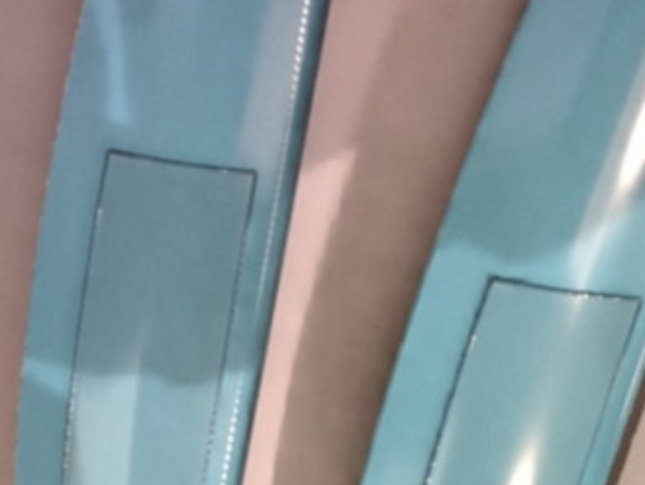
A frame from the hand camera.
Input: I'm checking: the point at (632, 430) further than 0.1 m from the camera? Format: JSON
Output: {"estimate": true}
Input: I'm trying to tell which is farther from the camera, the point at (195, 158) or the point at (618, 133). Format: JSON
Output: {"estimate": "point at (195, 158)"}
Input: Along the viewing direction, how far away is the point at (551, 471), in metres? Format: JSON
Output: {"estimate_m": 0.239}
Input: Checking: how far is the point at (407, 96) from my camera right now, in metres? Format: JSON
Output: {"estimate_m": 0.235}
Input: What's the camera depth reading for the point at (64, 394), in metres? Format: JSON
Output: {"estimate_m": 0.267}
Input: Along the viewing direction, how far away is the point at (436, 218), in metres? Format: JSON
Output: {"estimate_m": 0.242}
Input: Next, the distance between the point at (64, 394) and the point at (551, 471). I need it in metres. Format: JSON
Output: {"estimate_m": 0.106}
